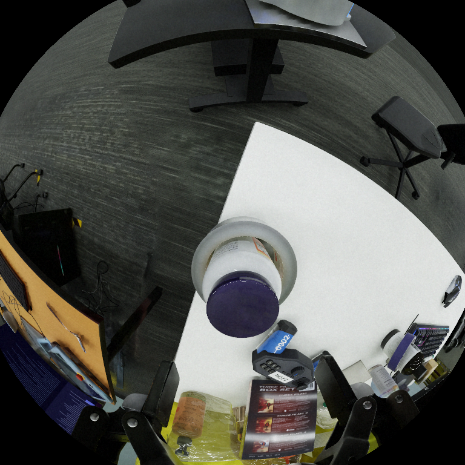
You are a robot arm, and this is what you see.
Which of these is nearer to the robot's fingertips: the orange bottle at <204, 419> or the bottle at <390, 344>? the orange bottle
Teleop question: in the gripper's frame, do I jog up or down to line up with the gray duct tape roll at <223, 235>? up
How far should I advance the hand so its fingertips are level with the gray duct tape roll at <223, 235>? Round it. 8 cm
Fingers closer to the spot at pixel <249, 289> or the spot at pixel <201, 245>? the spot at pixel <249, 289>
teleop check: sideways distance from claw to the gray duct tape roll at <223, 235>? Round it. 2 cm to the left
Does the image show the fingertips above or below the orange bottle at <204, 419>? above
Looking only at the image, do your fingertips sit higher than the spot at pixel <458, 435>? yes
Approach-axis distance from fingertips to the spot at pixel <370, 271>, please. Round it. 12 cm
